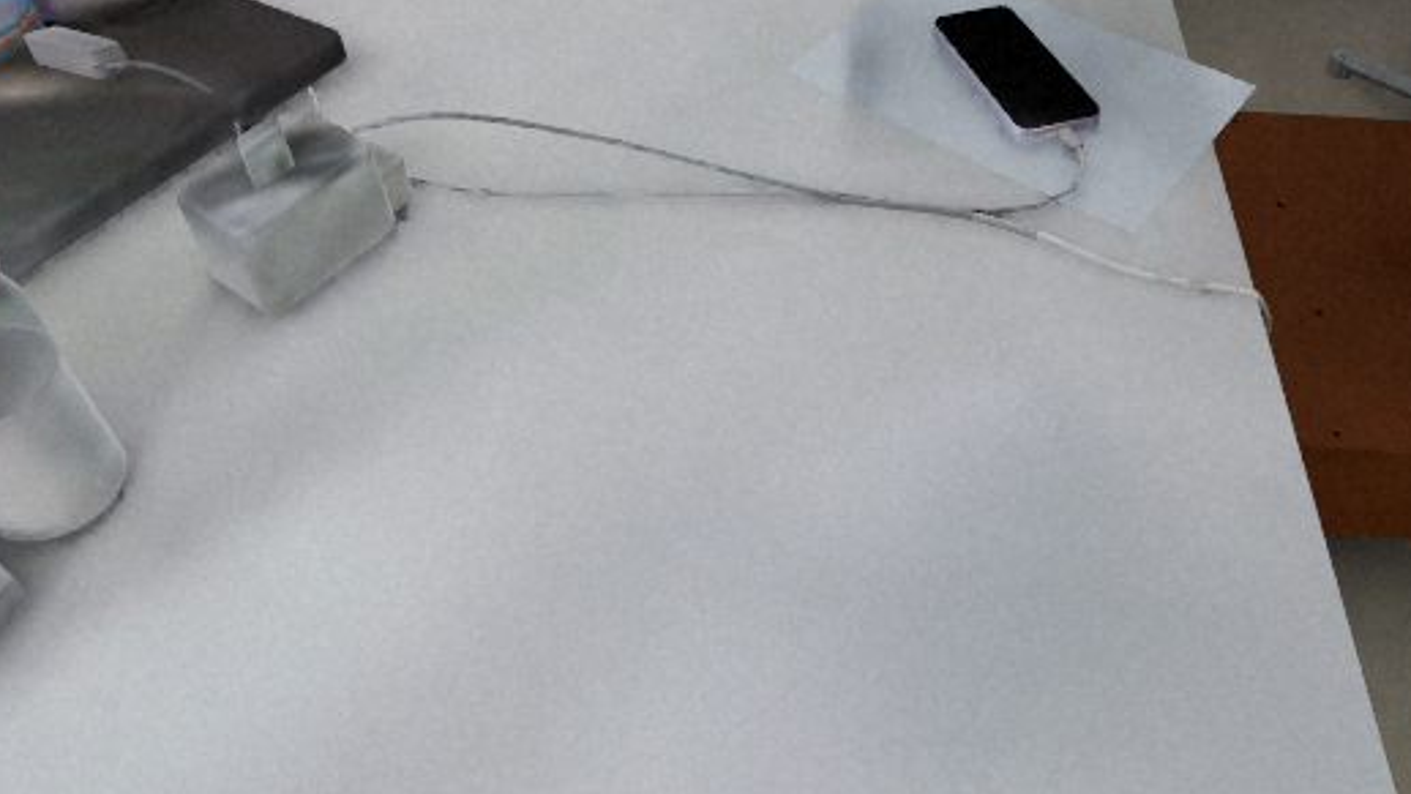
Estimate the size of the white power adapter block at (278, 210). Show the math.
Physical span: about 11.8 cm
Opposite edges: (207, 264), (370, 142)
Apparent span = sqrt((370 - 207)^2 + (264 - 142)^2) = 204 px
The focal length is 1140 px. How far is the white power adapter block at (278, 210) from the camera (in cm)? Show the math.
Depth = focal length * physical span / apparent span = 1140 * 11.8 / 204 = 65.9 cm
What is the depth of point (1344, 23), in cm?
236.3
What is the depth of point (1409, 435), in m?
1.19
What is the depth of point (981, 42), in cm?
88.5
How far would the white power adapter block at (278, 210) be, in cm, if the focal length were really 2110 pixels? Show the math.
Depth = focal length * physical span / apparent span = 2110 * 11.8 / 204 = 122.0 cm
